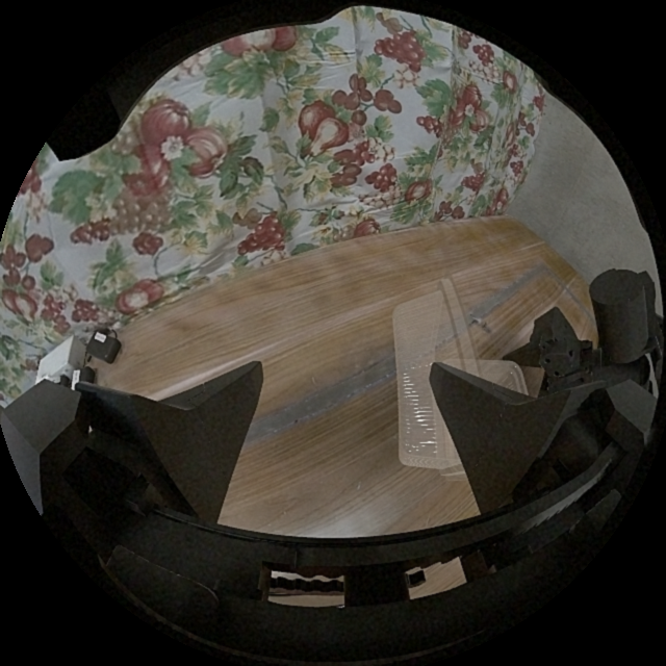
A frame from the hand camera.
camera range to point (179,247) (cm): 28.9
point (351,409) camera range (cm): 26.1
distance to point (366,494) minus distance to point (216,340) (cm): -10.5
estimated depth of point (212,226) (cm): 28.9
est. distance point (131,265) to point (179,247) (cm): 8.8
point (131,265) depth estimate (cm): 26.4
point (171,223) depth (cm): 25.4
